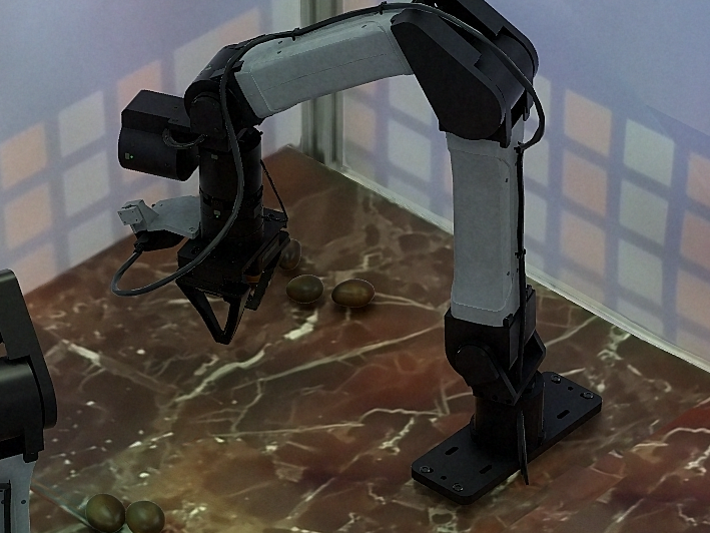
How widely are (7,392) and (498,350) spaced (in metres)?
0.64

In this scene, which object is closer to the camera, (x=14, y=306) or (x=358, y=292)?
(x=14, y=306)

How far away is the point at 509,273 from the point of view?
3379 mm

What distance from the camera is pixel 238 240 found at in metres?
3.47

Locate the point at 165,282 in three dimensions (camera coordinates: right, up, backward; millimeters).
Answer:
(-165, -14, -3359)

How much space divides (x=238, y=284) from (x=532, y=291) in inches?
10.51

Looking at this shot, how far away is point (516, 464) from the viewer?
346.4cm

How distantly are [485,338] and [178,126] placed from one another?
1.086 feet

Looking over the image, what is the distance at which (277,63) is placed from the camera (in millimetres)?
3346

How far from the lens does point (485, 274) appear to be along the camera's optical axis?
337.8 cm

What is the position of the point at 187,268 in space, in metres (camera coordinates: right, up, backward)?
(-0.146, -0.001, -3.353)

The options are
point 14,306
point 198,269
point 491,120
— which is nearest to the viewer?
point 14,306

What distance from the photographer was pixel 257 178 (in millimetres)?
3452

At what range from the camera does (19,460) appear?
2.93 meters

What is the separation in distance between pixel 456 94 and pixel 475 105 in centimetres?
1.9

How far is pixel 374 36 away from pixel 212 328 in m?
0.38

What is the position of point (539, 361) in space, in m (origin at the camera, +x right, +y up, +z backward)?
(0.166, -0.085, -3.472)

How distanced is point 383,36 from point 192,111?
20.3cm

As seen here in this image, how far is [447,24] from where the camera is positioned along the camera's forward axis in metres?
3.26

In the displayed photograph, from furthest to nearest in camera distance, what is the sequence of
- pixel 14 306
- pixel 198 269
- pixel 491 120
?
pixel 198 269 > pixel 491 120 > pixel 14 306

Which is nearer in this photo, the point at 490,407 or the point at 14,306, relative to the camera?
the point at 14,306

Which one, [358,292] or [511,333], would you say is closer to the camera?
[511,333]

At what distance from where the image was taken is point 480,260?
11.067ft
